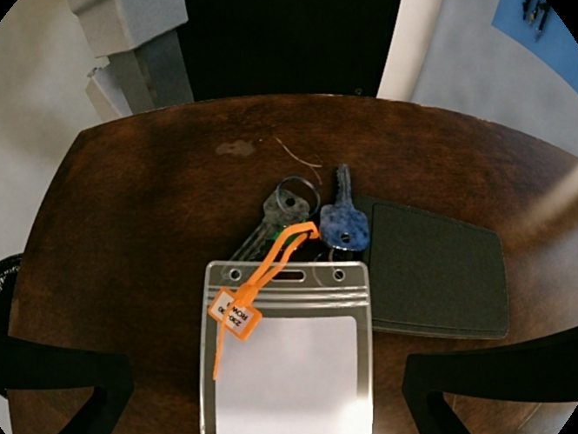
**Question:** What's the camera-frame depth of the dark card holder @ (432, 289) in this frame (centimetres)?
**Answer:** 9.3

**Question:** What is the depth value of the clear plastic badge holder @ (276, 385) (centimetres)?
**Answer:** 7.3

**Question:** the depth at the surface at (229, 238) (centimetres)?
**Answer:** 11.1

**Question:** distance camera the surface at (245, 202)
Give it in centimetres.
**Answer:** 12.2

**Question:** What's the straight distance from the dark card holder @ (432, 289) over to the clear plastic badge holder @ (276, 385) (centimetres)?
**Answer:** 7.9

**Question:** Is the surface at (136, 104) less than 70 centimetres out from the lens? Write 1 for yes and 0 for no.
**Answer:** 1

